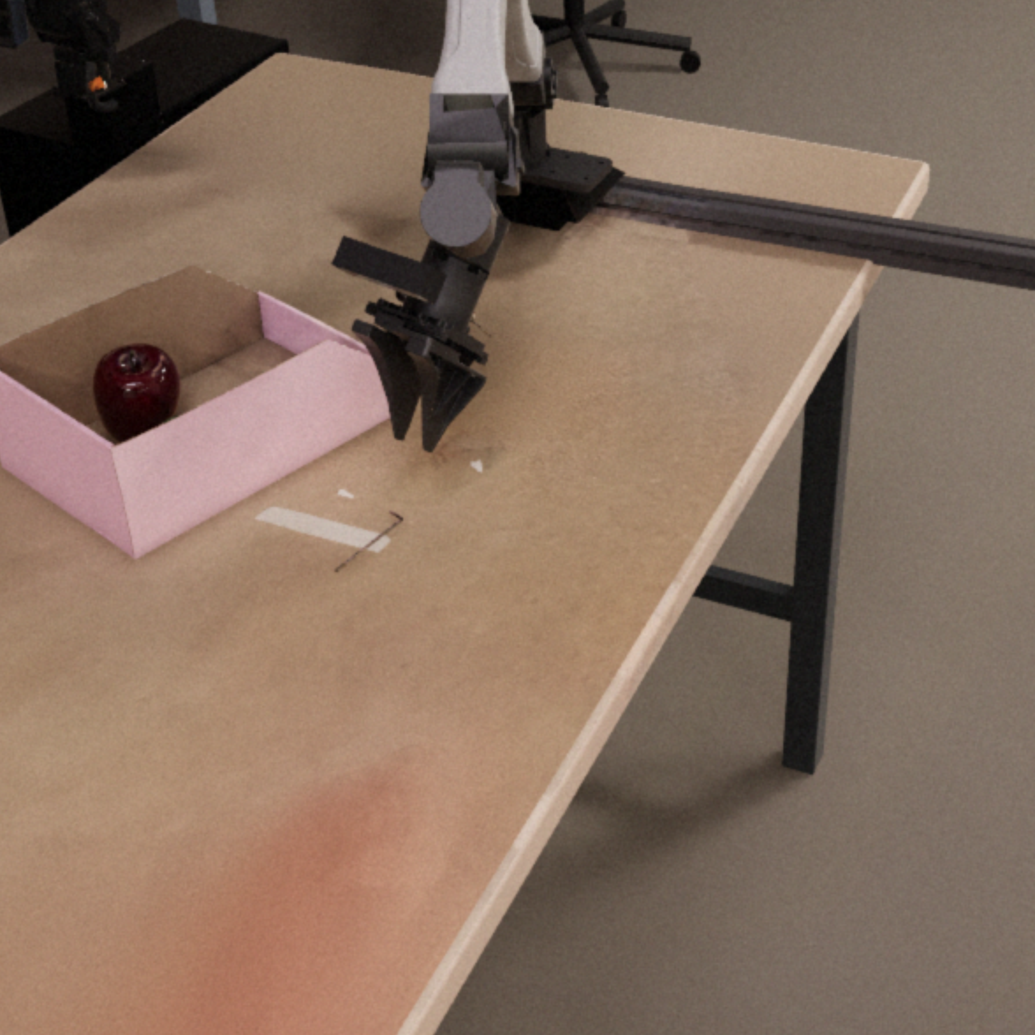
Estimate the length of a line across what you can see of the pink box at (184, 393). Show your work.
Actual size: about 32.3 cm
Edges: (17, 476), (323, 324)
Size in pixels = sqrt((323 - 17)^2 + (476 - 324)^2) = 342 px
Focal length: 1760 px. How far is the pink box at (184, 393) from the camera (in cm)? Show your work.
Distance = focal length * actual size / size in pixels = 1760 * 32.3 / 342 = 166.2 cm
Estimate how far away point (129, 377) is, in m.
1.586
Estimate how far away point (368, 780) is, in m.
1.284
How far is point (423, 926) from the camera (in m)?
1.174
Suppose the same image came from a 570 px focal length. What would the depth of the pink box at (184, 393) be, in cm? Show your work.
Distance = focal length * actual size / size in pixels = 570 * 32.3 / 342 = 53.8 cm
